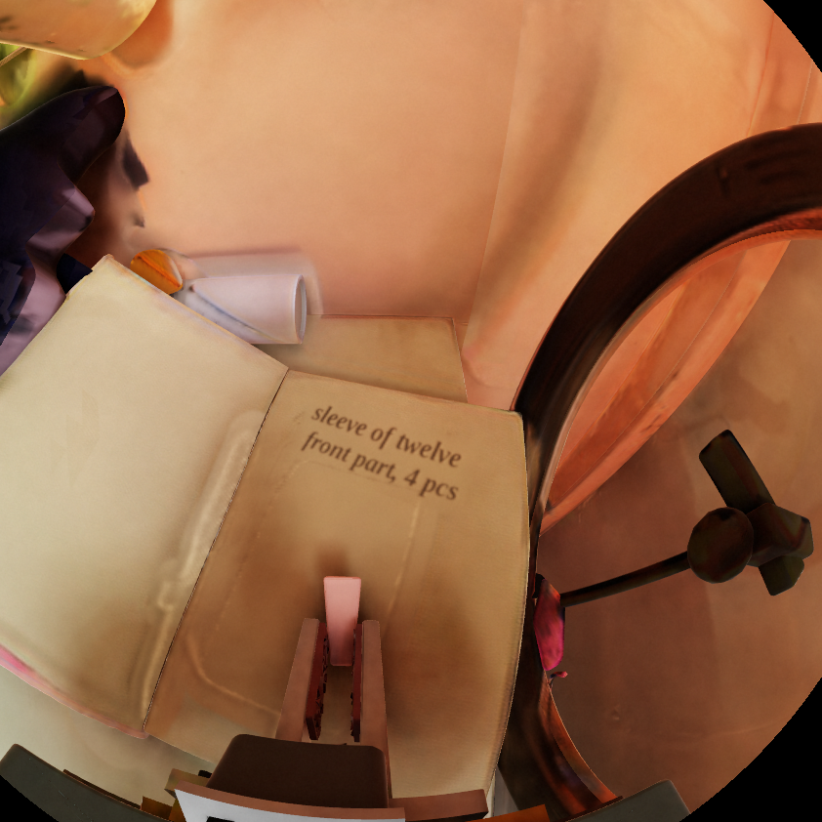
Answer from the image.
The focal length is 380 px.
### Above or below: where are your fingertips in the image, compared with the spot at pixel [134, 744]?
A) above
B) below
A

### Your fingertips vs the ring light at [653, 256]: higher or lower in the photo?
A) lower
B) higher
A

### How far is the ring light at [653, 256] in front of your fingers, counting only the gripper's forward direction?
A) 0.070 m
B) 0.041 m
B

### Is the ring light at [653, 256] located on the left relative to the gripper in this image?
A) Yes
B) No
B

